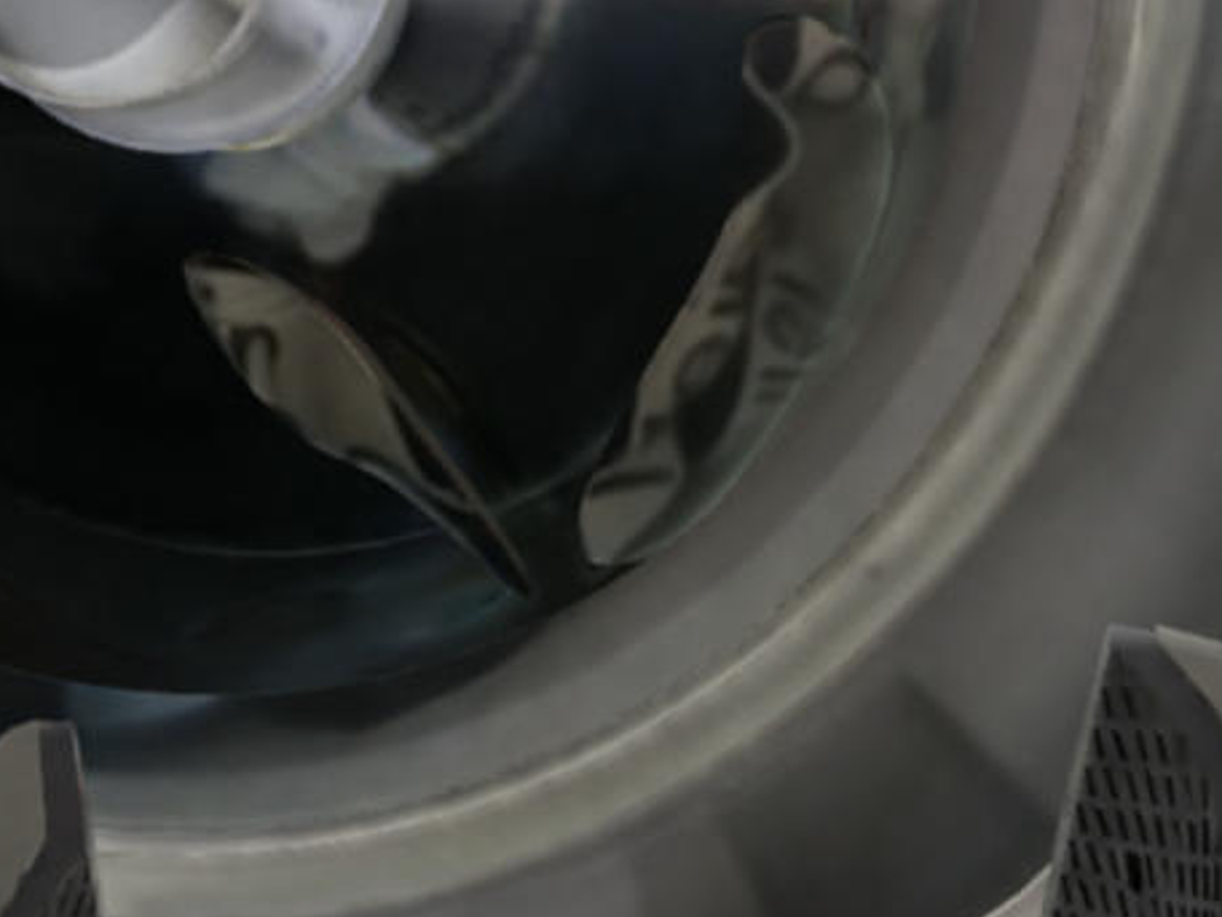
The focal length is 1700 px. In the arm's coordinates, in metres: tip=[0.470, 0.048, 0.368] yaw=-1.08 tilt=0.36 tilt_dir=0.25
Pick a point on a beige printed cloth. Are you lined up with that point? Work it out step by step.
Beige printed cloth: at (727, 355)
Going straight down, the gripper lands at: (450, 197)
Error right in the image ≈ 0.073 m
Error up in the image ≈ -0.032 m
Image right, in the arm's axes = (cos(yaw), sin(yaw)) = (cos(-1.08), sin(-1.08)) = (0.471, -0.882)
Image up, in the arm's axes = (-sin(yaw), cos(yaw)) = (0.882, 0.471)
Move = error right × image right + error up × image up = 0.073 × (0.471, -0.882) + (-0.032) × (0.882, 0.471) = (0.006, -0.079) m
Goal = tip + move = (0.470, 0.048) + (0.006, -0.079) = (0.476, -0.031) m
Length of the move = √(0.006² + (-0.079)²) = 0.079 m
Lined up (within 0.02 m)? 0.079 ≥ 0.02, so no
